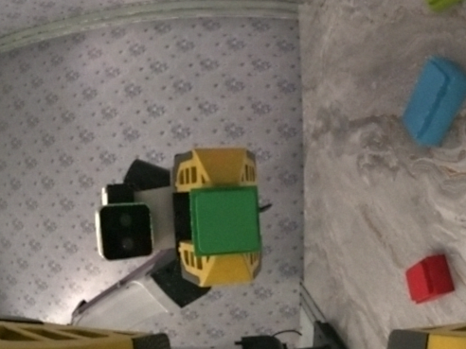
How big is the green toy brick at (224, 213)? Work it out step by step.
True size ~ 3.2 cm
Endpoints: (223, 186), (227, 255)
Apparent size = sqrt((227 - 223)**2 + (255 - 186)**2) = 69 px
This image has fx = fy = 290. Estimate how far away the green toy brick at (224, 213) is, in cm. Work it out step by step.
Distance from the camera = focal length * true size / apparent size = 290 * 3.2 / 69 = 13.4 cm
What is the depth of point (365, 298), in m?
0.351
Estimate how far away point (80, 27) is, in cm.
60.0
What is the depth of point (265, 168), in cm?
70.9
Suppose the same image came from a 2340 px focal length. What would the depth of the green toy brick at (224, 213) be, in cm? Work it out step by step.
Distance from the camera = focal length * true size / apparent size = 2340 * 3.2 / 69 = 108.5 cm
